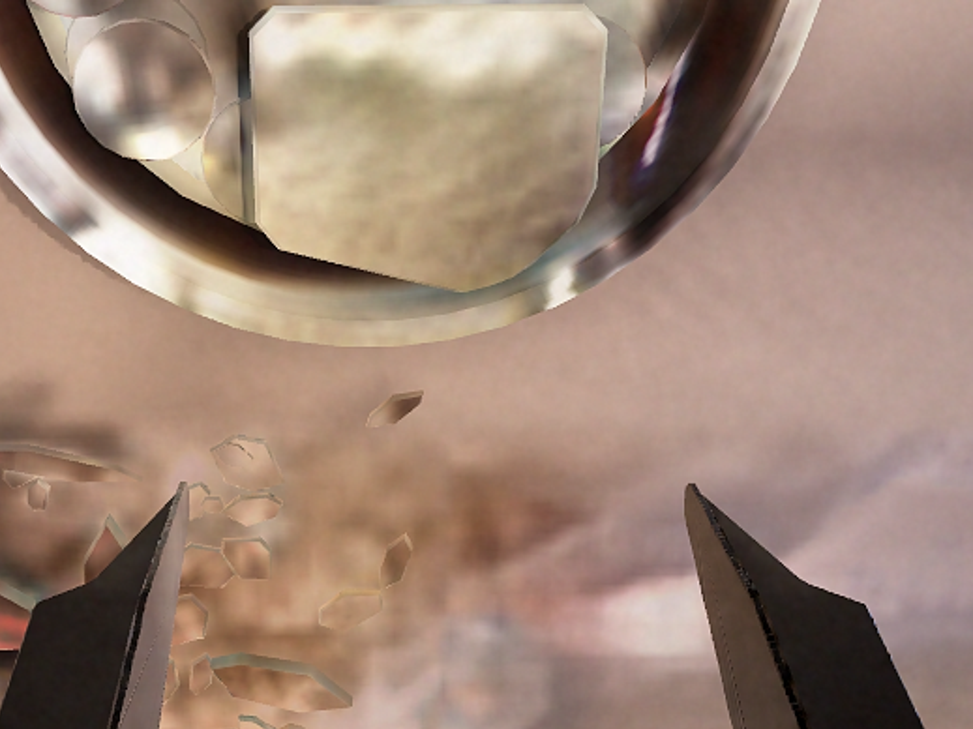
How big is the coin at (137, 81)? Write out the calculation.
Physical span ≈ 2.4 cm
Opposite edges: (93, 37), (196, 140)
Apparent span = sqrt((196 - 93)^2 + (140 - 37)^2) = 146 px
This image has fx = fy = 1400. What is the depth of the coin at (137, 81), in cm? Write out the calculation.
Depth = focal length * physical span / apparent span = 1400 * 2.4 / 146 = 23.0 cm
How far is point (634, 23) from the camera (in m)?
0.241
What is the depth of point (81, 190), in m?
0.243
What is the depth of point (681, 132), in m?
0.244
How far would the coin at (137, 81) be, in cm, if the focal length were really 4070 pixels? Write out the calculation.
Depth = focal length * physical span / apparent span = 4070 * 2.4 / 146 = 66.9 cm
